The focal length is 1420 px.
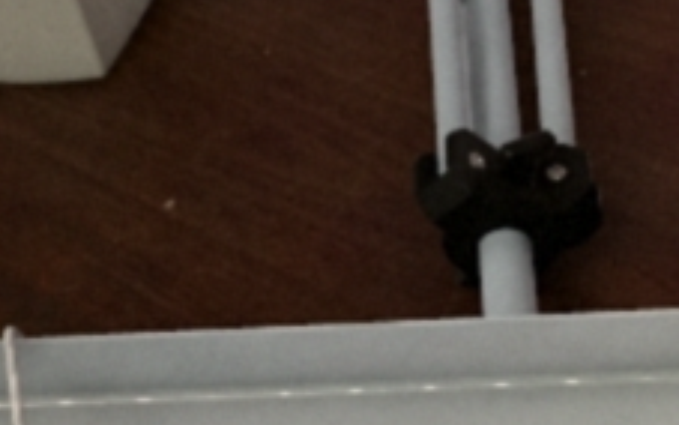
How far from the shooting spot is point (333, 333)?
1.283 ft

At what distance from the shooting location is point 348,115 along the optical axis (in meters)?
0.658

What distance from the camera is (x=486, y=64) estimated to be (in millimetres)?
577

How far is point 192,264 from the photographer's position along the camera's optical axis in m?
0.605

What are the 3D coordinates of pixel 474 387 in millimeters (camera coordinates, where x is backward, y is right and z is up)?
(-412, 39, -51)

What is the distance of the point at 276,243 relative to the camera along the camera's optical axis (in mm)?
603

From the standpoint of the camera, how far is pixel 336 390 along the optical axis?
42.0cm

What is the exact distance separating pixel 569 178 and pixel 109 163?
24.5cm

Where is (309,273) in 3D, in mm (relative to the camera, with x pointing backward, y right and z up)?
(-585, -12, -25)

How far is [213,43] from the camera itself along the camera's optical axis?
2.378 feet

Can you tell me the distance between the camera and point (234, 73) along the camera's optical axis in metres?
0.702

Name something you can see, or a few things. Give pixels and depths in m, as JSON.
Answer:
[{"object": "white metronome", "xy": [7, 34], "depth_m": 0.719}]
